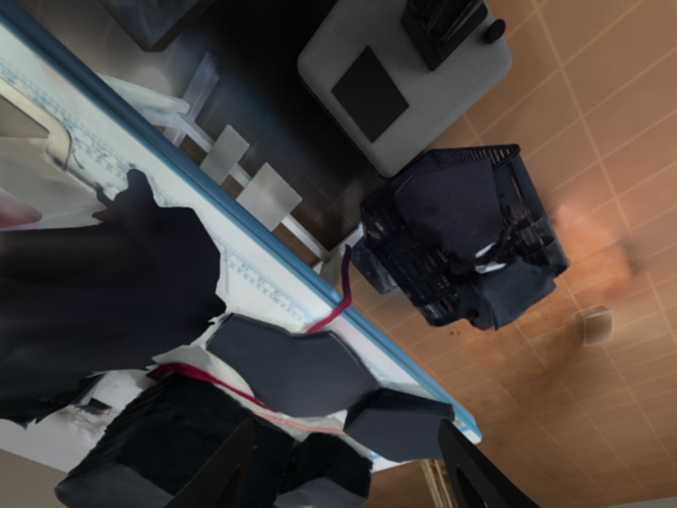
From the camera, how far is the dark cloth located at [487, 280] (inches)? Leave out the unit.
18.2
From the camera, how far is the dark red fabric strip located at [162, 369] (inches)? Leave out the unit.
13.6
From the camera, how far is point [412, 231] (inches)? Leave out the unit.
18.6
From the camera, how far is point [361, 90] (inches)? Leave out the unit.
24.6
